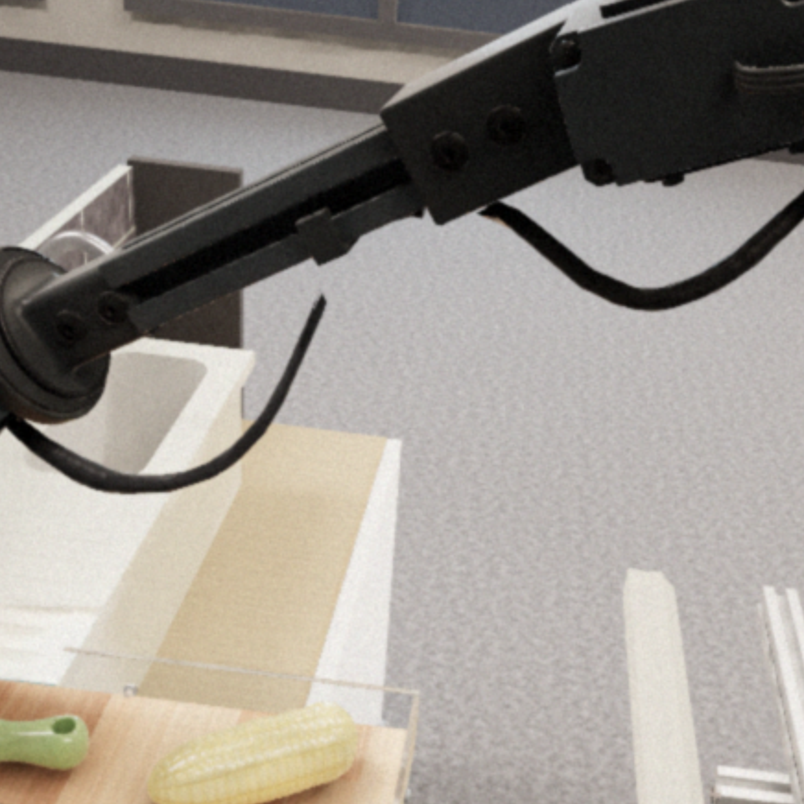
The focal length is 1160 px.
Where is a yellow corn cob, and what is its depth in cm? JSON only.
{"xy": [308, 744], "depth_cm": 48.5}
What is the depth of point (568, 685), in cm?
137.8
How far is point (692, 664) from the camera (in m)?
1.432
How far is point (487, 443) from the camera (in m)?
1.858
